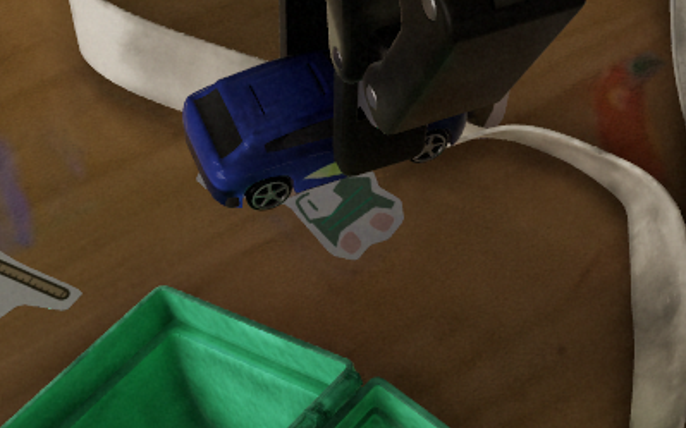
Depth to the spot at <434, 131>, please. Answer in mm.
346
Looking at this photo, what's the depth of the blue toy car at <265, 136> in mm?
331
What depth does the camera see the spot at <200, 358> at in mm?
391
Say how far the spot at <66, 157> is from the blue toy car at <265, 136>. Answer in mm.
148
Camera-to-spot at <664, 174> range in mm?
466
